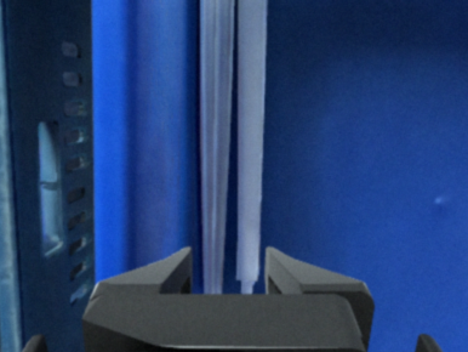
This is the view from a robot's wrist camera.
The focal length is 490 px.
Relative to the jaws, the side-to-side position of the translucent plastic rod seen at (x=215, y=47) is 0.6cm left.
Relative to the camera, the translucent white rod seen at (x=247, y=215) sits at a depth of 25.5cm.
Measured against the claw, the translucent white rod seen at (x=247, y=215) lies right.
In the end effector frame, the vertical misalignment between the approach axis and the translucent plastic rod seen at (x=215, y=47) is 8.0cm up.
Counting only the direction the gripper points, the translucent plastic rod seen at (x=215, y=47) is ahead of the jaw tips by 6.5cm.
